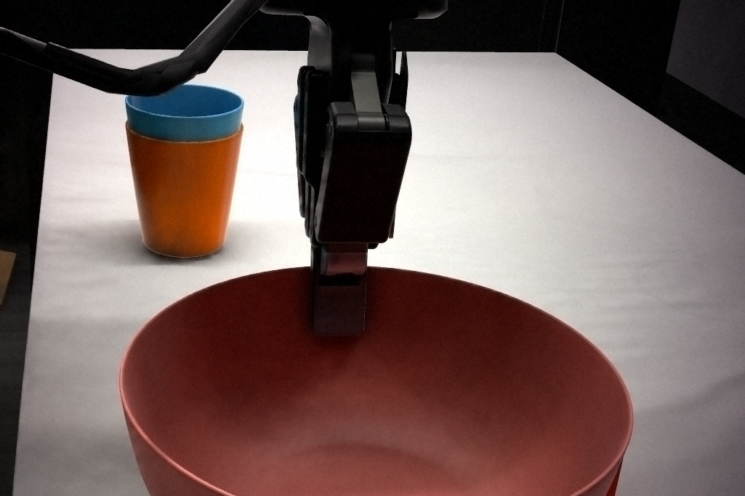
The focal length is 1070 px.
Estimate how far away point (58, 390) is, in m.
0.56
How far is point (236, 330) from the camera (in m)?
0.42
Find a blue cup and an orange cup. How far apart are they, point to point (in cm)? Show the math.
Blue cup: pixel (156, 119), depth: about 66.1 cm
Orange cup: pixel (183, 192), depth: about 68.4 cm
Difference across the image: about 4.6 cm
Depth difference = 68.4 - 66.1 = 2.3 cm
Straight-line distance = sqrt(difference across the image^2 + depth difference^2) = sqrt(4.6^2 + 2.3^2) = 5.1 cm
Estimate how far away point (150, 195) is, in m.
0.69
